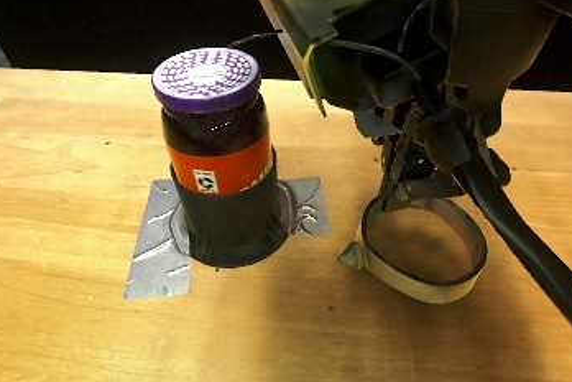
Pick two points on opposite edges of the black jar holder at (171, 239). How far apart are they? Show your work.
Real size ≈ 16.8 cm
Edge pixels: (138, 236), (325, 202)
Size in the image = √((325 − 138)² + (236 − 202)²) = 190 px
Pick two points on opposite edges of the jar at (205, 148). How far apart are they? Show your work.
Real size ≈ 6.6 cm
Edge pixels: (169, 154), (270, 138)
Size in the image = √((270 − 169)² + (154 − 138)²) = 102 px
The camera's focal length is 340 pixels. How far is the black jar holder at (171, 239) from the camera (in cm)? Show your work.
Distance from the camera = focal length × real size ÷ size in the image = 340 × 16.8 ÷ 190 = 30.1 cm
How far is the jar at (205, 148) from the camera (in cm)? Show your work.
Distance from the camera = focal length × real size ÷ size in the image = 340 × 6.6 ÷ 102 = 22.0 cm
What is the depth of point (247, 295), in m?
0.253
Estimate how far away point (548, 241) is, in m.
0.279
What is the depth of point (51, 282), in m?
0.263
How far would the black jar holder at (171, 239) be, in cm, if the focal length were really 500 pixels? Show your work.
Distance from the camera = focal length × real size ÷ size in the image = 500 × 16.8 ÷ 190 = 44.2 cm
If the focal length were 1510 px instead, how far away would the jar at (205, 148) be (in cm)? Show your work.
Distance from the camera = focal length × real size ÷ size in the image = 1510 × 6.6 ÷ 102 = 97.7 cm
